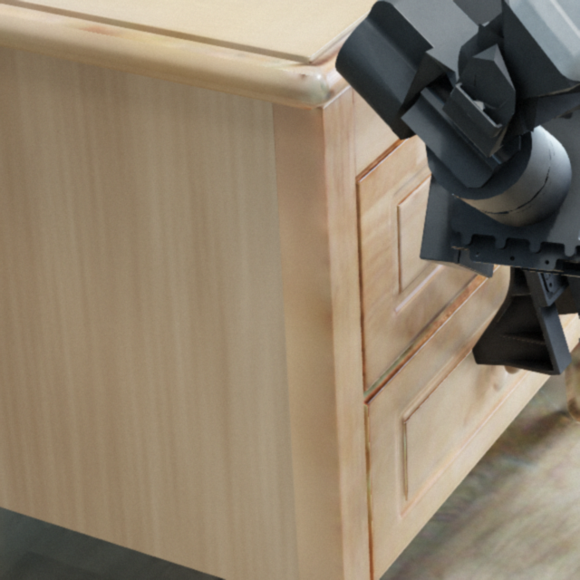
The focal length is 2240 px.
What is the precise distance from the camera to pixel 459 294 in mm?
1552

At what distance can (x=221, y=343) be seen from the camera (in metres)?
1.426

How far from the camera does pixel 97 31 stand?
1328 mm

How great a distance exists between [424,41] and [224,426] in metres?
0.387

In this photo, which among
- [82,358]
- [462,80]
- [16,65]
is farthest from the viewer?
[82,358]

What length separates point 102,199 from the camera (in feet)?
4.657

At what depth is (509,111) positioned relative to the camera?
3.620 ft

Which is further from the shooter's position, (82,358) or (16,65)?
(82,358)

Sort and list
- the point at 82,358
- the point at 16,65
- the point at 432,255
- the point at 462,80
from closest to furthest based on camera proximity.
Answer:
the point at 462,80 → the point at 432,255 → the point at 16,65 → the point at 82,358

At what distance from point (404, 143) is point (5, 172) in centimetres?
26.2

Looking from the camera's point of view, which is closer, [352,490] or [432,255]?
[432,255]

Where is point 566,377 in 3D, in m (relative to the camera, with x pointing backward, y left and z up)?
(-1.857, -0.230, -0.073)

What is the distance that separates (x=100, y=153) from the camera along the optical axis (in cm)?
140.2

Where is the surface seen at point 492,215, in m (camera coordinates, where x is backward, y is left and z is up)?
(-1.221, -0.111, 0.041)

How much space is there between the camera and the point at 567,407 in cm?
187.5

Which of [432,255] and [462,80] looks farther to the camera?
[432,255]

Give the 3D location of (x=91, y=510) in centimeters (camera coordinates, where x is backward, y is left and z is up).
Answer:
(-156.5, 13.9, -15.4)

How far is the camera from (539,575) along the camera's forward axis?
1.697 m

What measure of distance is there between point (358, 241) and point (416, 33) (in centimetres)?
24.0

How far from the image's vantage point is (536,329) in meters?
1.528

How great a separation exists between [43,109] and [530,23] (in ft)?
1.399

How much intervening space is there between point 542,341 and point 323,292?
218 millimetres

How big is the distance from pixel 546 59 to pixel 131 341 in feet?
1.541
